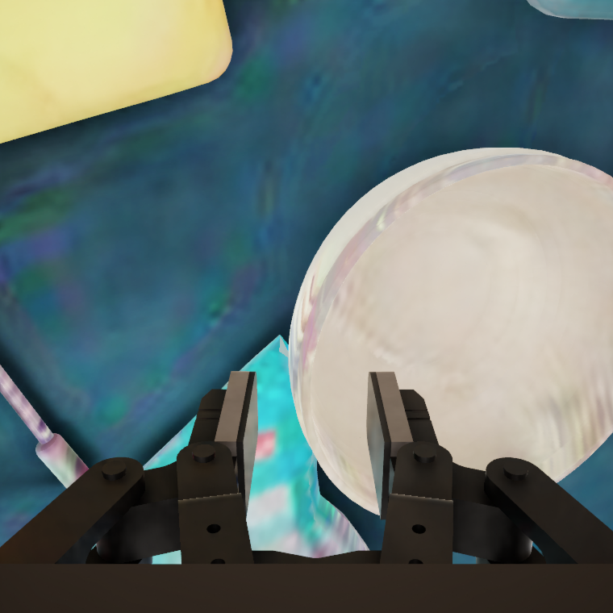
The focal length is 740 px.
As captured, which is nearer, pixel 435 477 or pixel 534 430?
pixel 435 477

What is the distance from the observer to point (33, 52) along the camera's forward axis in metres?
0.19

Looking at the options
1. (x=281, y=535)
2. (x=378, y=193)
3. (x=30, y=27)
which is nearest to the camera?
(x=30, y=27)

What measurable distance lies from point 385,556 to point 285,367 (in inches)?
5.47

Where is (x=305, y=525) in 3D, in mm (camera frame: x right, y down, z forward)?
(0, 82, 278)

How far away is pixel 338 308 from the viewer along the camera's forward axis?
25.2cm

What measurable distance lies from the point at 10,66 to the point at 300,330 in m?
0.10

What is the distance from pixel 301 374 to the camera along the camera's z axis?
0.689ft

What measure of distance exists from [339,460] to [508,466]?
90mm

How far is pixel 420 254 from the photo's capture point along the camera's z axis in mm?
260

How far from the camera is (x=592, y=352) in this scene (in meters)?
0.26

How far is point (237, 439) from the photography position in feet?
0.55

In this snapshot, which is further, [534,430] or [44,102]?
[534,430]

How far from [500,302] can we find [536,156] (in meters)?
0.08

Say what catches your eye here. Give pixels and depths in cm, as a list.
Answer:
- white bowl (358, 217): 20.8 cm

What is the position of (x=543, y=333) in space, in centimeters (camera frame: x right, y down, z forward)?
(8.7, 1.0, 27.3)

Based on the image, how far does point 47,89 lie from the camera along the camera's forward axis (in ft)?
0.63

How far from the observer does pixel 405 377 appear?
27.7 centimetres
